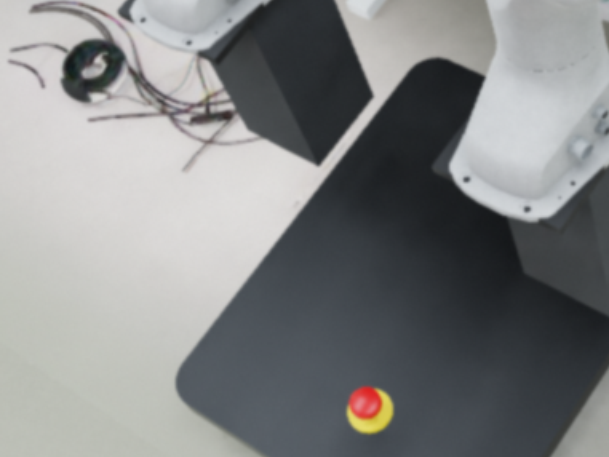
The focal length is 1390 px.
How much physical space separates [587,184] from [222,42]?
504mm

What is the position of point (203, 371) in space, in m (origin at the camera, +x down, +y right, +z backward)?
(0.219, -0.153, -2.153)

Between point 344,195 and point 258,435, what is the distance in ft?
1.370

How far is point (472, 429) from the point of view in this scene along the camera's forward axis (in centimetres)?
198.3

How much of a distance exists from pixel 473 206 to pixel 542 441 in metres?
0.407

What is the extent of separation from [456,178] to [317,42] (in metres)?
0.444

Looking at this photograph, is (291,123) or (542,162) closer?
(542,162)

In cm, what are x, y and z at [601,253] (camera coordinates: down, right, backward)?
(3.0, 35.6, -164.7)

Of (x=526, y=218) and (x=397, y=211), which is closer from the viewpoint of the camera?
(x=526, y=218)

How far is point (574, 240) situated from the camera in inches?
65.36

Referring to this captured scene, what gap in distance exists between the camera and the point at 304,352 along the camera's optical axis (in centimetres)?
212.1

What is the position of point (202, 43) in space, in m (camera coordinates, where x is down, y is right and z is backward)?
(-0.227, -0.125, -1.727)

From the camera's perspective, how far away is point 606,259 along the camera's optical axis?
167.0cm

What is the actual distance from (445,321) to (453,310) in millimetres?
21

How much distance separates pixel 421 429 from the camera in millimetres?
2005

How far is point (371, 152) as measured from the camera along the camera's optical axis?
7.446 feet

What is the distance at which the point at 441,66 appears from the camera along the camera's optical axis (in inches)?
91.24

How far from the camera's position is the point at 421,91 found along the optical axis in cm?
230.3

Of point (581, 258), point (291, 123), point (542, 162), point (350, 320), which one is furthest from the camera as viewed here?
point (350, 320)

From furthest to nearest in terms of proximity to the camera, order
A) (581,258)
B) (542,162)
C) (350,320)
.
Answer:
(350,320)
(581,258)
(542,162)

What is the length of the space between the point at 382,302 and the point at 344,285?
0.235 feet

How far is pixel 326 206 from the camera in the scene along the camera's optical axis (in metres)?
2.241

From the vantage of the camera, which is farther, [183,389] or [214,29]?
[183,389]
